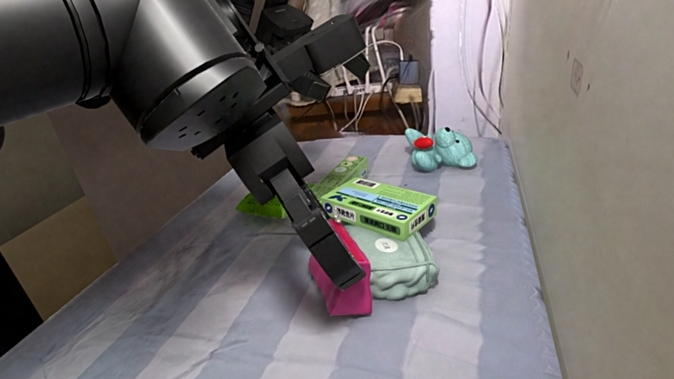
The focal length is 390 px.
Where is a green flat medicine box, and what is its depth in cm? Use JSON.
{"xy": [398, 212], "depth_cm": 44.3}
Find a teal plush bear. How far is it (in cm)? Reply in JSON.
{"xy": [448, 147], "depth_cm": 62.2}
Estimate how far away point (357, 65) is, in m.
0.595
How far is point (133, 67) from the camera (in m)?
0.187
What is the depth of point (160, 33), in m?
0.185
